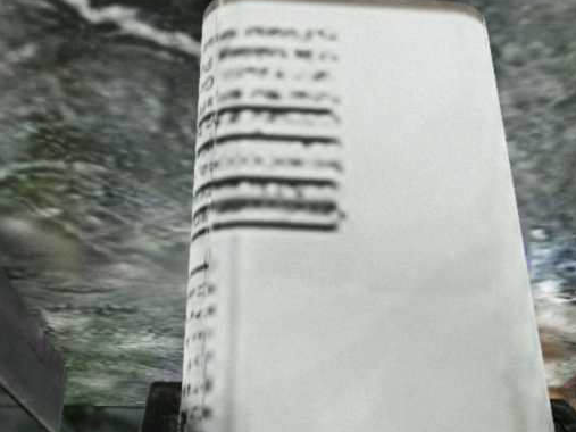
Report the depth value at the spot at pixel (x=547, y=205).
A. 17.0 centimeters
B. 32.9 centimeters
B.
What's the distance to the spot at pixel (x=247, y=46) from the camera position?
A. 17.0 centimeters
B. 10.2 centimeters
A.
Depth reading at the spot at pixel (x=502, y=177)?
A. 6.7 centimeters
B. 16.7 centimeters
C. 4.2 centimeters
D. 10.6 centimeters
B.
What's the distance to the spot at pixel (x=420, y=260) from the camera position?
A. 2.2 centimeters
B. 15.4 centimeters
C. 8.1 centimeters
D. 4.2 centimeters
B.
